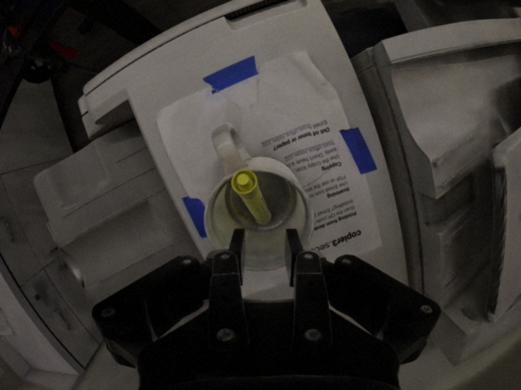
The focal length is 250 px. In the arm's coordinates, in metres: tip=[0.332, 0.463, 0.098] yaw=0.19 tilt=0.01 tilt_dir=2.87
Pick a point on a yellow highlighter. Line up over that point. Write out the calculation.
Yellow highlighter: at (265, 215)
Spot straight below the gripper: (264, 209)
Gap right in the image ≈ 0.001 m
Gap up in the image ≈ -0.012 m
Image right, in the arm's axes = (cos(yaw), sin(yaw)) = (cos(0.19), sin(0.19)) = (0.982, 0.189)
Image up, in the arm's axes = (-sin(yaw), cos(yaw)) = (-0.189, 0.982)
Move = gap right · image right + gap up · image up = 0.001 · (0.982, 0.189) + (-0.012) · (-0.189, 0.982) = (0.003, -0.012) m
Goal = tip + move = (0.332, 0.463) + (0.003, -0.012) = (0.335, 0.451) m
Distance to move = √(0.003² + (-0.012)²) = 0.012 m
Lined up before moving (within 0.02 m)? 0.012 < 0.02, so yes
